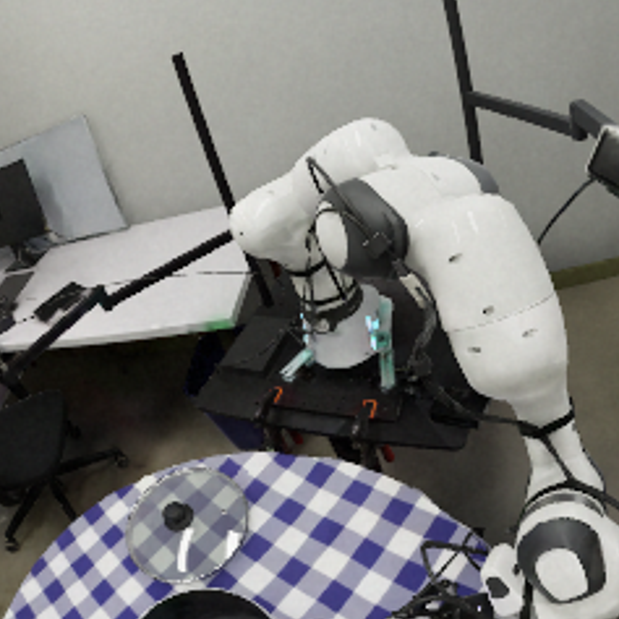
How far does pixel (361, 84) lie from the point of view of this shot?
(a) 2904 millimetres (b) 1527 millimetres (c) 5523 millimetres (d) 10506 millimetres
(b)
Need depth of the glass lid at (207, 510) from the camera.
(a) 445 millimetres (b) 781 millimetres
(b)
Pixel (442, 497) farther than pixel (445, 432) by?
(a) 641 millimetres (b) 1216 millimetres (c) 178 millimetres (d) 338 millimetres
(a)
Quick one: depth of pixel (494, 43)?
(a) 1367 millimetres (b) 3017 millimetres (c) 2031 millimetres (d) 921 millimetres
(a)
